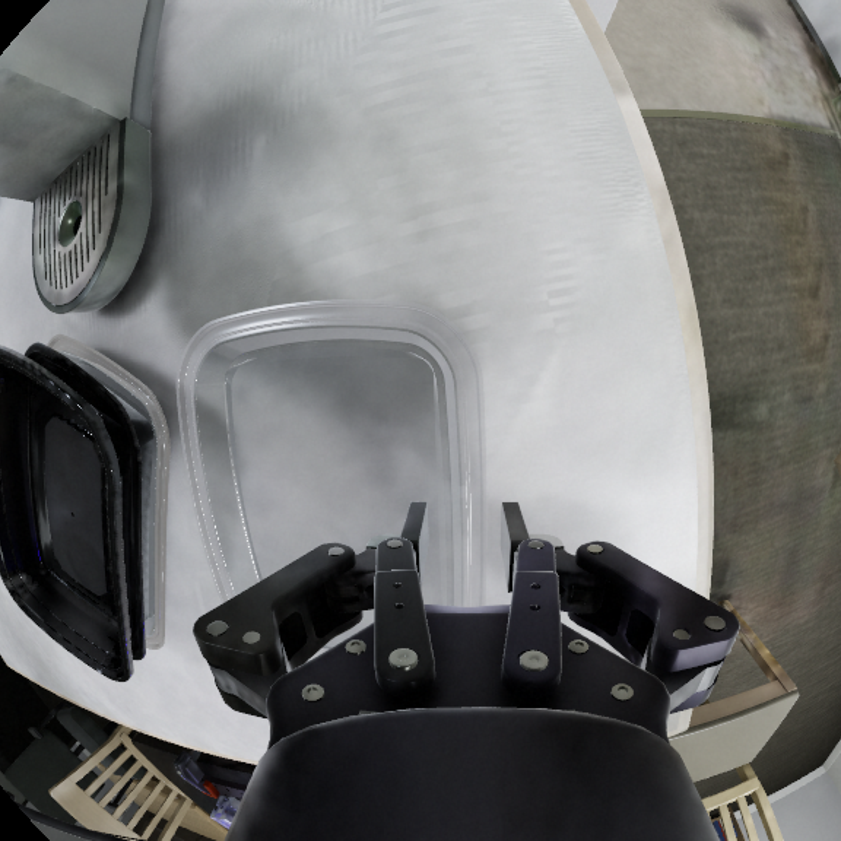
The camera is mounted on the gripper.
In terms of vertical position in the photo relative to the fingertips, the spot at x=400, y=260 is further up.
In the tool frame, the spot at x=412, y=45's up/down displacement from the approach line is 24.2 centimetres up.
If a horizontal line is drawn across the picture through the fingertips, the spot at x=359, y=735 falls below it.
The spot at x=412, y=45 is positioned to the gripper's left.
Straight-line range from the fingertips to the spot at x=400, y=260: 12.1 centimetres.
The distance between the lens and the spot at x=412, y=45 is 14.8 centimetres.
